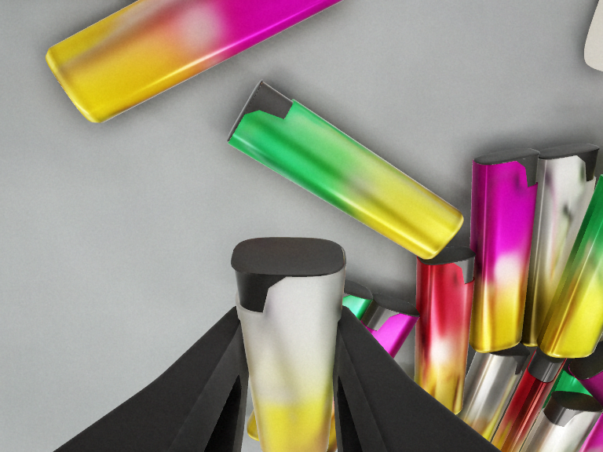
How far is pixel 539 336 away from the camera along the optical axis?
14.8 cm

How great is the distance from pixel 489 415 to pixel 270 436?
115 mm

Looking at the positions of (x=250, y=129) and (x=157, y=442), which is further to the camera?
(x=250, y=129)

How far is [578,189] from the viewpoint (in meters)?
0.126

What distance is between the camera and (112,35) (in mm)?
94

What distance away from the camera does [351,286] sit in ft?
0.454

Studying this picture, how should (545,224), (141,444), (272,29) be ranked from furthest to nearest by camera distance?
(545,224), (272,29), (141,444)

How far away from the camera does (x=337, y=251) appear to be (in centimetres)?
6.8

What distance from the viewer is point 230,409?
74mm

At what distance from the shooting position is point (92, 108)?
0.330 ft

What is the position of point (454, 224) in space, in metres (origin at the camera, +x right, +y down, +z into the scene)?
(0.051, -0.001, 0.127)

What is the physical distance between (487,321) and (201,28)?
139mm

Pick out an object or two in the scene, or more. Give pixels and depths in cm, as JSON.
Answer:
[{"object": "pink-gold lighter", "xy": [515, 173], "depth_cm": 12.1}, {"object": "red lighter", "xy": [524, 398], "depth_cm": 16.0}]

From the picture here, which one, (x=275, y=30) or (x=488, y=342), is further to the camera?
(x=488, y=342)

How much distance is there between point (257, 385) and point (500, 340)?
0.109 metres

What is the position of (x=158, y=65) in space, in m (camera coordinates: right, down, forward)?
(-0.037, -0.041, 0.098)

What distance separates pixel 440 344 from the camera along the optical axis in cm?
14.8
